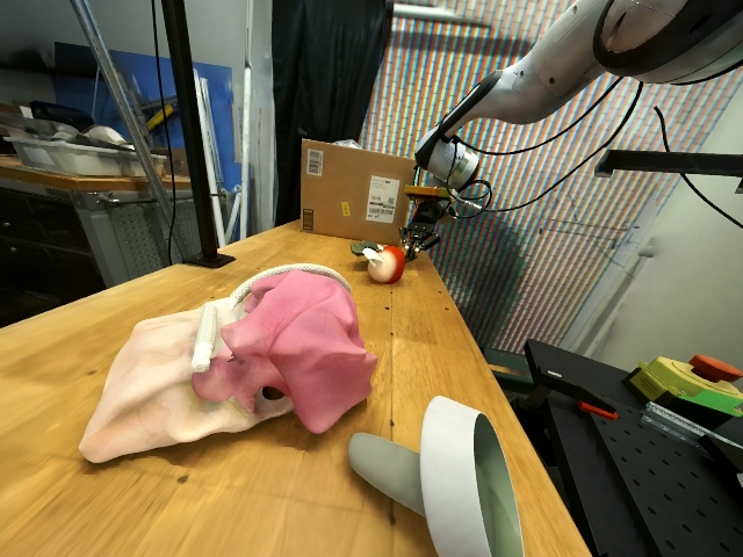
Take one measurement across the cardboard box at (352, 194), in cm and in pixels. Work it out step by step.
Physical size ≈ 31.1 cm
Opposite edges: (345, 238), (360, 148)
Size in pixels = √((360 - 345)² + (238 - 148)²) = 91 px
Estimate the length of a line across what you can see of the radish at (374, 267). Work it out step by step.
Physical size ≈ 8.2 cm
Opposite edges: (371, 279), (380, 246)
Size in pixels = √((380 - 371)² + (279 - 246)²) = 34 px
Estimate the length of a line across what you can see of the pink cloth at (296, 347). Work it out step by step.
Physical size ≈ 13.0 cm
Opposite edges: (224, 325), (373, 371)
Size in pixels = √((373 - 224)² + (371 - 325)²) = 156 px
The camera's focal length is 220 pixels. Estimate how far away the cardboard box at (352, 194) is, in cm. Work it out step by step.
Distance from the camera = focal length · physical size / size in pixels = 220 · 31.1 / 91 = 75.2 cm
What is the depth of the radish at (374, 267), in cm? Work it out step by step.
Distance from the camera = focal length · physical size / size in pixels = 220 · 8.2 / 34 = 53.1 cm
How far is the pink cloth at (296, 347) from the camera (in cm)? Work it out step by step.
Distance from the camera = focal length · physical size / size in pixels = 220 · 13.0 / 156 = 18.3 cm
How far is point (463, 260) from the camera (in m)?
1.31
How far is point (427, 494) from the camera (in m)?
0.11
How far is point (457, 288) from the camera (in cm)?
137.5
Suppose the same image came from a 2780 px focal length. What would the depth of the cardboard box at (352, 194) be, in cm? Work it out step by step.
Distance from the camera = focal length · physical size / size in pixels = 2780 · 31.1 / 91 = 950.1 cm
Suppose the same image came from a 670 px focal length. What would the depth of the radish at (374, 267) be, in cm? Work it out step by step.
Distance from the camera = focal length · physical size / size in pixels = 670 · 8.2 / 34 = 161.6 cm
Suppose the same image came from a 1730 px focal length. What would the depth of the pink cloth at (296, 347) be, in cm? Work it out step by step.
Distance from the camera = focal length · physical size / size in pixels = 1730 · 13.0 / 156 = 144.2 cm
